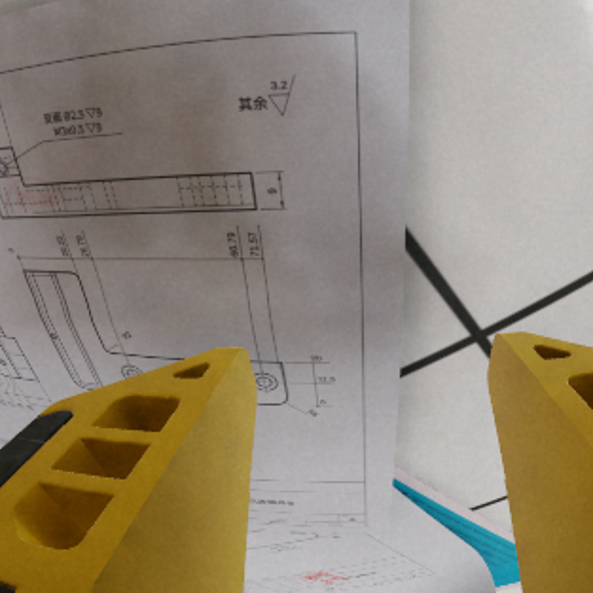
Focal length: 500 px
Is it the case that the white paper sheet near (431, 552) is closer to the camera than pixel (67, 161)? Answer: no
Between pixel (10, 243) and pixel (184, 573), which is further from where the shot was taken? Answer: pixel (10, 243)
Does pixel (2, 396) appear deeper in the image than pixel (53, 44)? Answer: yes
What depth would a depth sensor at the camera report for pixel (495, 353)? Answer: 0.087 m
Need depth of pixel (315, 107) from the camera. Answer: 0.092 m
